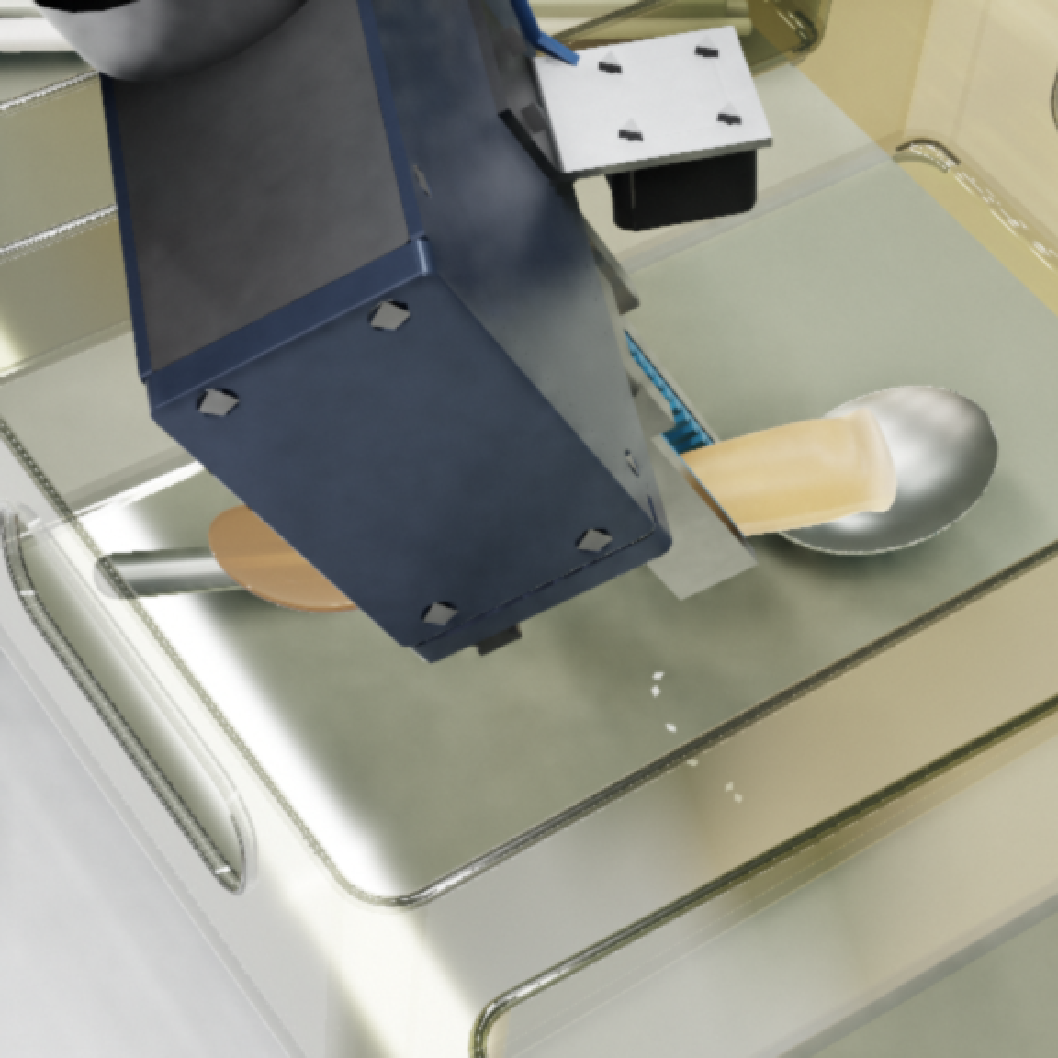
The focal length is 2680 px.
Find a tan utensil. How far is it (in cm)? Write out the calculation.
Location: (776, 478)
Endpoints: (780, 426), (801, 527)
Apparent size = sqrt((801 - 780)**2 + (527 - 426)**2) = 103 px
Real size ~ 2.0 cm
Depth = focal length * real size / apparent size = 2680 * 2.0 / 103 = 52.0 cm
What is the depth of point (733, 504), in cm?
50.4
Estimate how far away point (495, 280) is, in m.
0.361
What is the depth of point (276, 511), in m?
0.364
